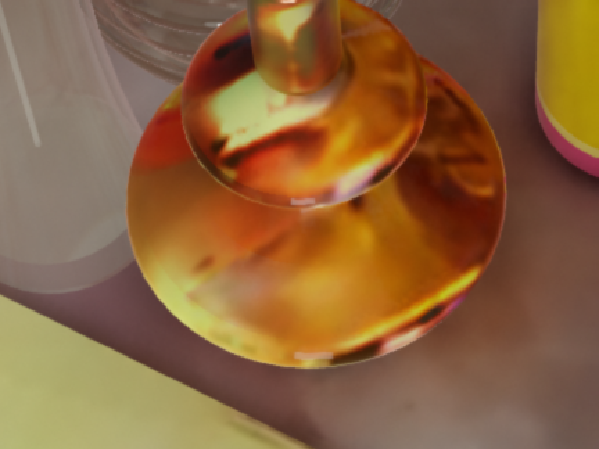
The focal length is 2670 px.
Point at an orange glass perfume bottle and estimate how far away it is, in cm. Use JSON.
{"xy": [307, 232], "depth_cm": 54.5}
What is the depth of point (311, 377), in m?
0.60
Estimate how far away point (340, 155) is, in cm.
52.1
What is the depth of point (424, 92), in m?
0.53
